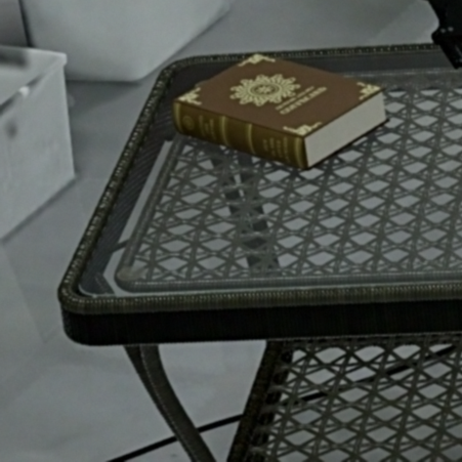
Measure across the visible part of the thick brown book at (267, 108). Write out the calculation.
Physical span ≈ 23.1 cm
Edge pixels: (193, 88), (367, 135)
Span in pixels = sqrt((367 - 193)^2 + (135 - 88)^2) = 180 px
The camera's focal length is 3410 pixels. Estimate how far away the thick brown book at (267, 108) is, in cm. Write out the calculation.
Depth = focal length * physical span / span in pixels = 3410 * 23.1 / 180 = 437.6 cm
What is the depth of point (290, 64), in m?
4.20
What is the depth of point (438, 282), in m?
3.74
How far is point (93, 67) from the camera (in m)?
5.91
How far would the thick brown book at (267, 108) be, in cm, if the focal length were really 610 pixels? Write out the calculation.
Depth = focal length * physical span / span in pixels = 610 * 23.1 / 180 = 78.3 cm
